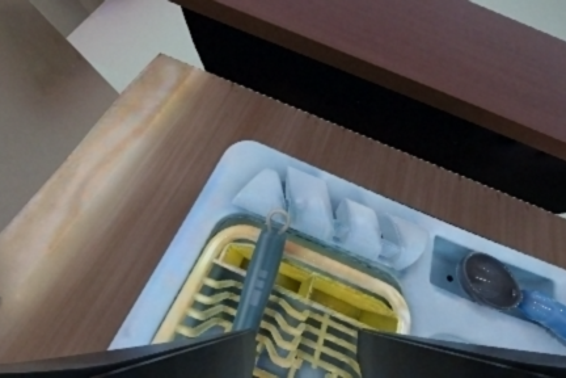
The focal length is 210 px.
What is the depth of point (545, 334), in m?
0.14
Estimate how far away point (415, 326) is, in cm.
12.7
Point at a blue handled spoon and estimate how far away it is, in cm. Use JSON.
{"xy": [491, 284], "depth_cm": 14.9}
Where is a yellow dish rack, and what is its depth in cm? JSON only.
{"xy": [339, 302], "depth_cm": 15.7}
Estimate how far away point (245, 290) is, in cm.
10.4
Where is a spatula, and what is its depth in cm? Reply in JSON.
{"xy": [249, 316], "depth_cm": 10.4}
